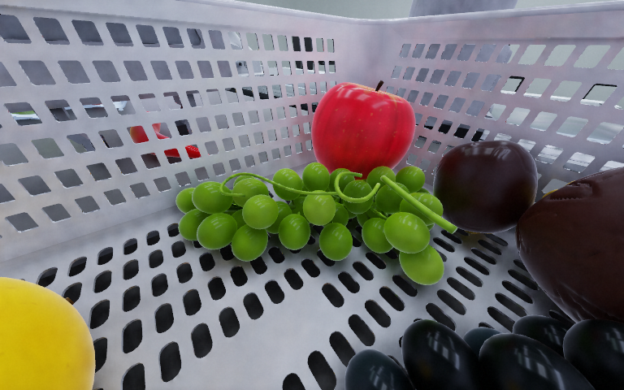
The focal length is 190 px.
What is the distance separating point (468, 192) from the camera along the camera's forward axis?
92 mm

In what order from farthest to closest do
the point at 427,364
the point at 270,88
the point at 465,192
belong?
the point at 270,88
the point at 465,192
the point at 427,364

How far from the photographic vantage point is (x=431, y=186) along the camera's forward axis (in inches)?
5.62

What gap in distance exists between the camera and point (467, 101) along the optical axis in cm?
12.1

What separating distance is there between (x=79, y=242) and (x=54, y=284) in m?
0.022

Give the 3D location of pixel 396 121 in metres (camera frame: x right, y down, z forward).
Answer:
(0.045, -0.040, 0.104)

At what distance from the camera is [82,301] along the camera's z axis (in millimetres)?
76

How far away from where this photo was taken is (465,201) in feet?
0.308

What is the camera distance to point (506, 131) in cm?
11.0

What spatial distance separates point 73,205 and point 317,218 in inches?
4.58

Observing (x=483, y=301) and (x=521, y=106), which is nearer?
(x=483, y=301)

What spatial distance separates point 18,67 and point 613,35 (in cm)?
24.0

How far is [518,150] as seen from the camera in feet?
0.284

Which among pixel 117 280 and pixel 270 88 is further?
pixel 270 88

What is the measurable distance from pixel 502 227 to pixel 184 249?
162mm

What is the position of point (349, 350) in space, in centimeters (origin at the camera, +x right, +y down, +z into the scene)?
(1.4, 5.9, 7.3)

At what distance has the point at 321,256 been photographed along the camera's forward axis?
105 millimetres
